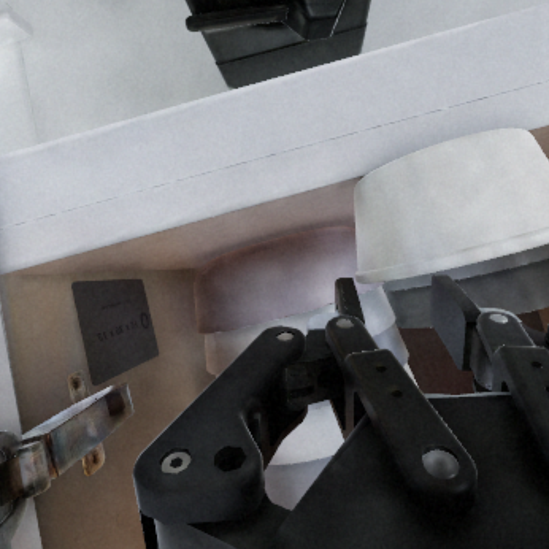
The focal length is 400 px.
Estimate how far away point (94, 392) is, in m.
0.216
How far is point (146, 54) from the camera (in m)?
0.558
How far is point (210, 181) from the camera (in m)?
0.170
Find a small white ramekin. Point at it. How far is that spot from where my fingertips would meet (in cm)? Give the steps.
Where the fingertips would meet: at (391, 298), depth ≈ 17.0 cm
Small white ramekin: at (411, 214), depth ≈ 14.0 cm
Ahead = object depth - fingertip depth = 14.0 - 17.0 = -3.0 cm
Right of the fingertips ≈ 0.2 cm
Down from the fingertips ≈ -3.4 cm
Total distance = sqrt(ahead^2 + right^2 + down^2) = sqrt((-3.0)^2 + 0.2^2 + (-3.4)^2) = 4.5 cm
